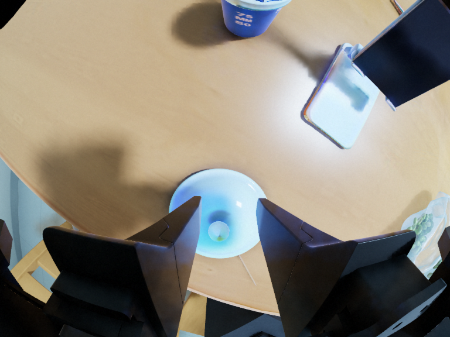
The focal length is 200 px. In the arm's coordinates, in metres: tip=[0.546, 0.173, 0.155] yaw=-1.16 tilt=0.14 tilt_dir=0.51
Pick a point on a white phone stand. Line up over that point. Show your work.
White phone stand: at (353, 105)
Going straight down, the gripper lands at: (225, 174)
Gap right in the image ~ 0.132 m
Gap up in the image ~ 0.080 m
Image right, in the arm's axes = (cos(yaw), sin(yaw)) = (cos(-1.16), sin(-1.16)) = (0.399, -0.917)
Image up, in the arm's axes = (-sin(yaw), cos(yaw)) = (0.917, 0.399)
Move = gap right * image right + gap up * image up = 0.132 * (0.399, -0.917) + 0.080 * (0.917, 0.399) = (0.126, -0.089) m
New position = tip + move = (0.546, 0.173) + (0.126, -0.089) = (0.672, 0.084) m
Length of the move = sqrt(0.126**2 + (-0.089)**2) = 0.154 m
Lined up already (within 0.02 m)? 0.154 >= 0.02, so no
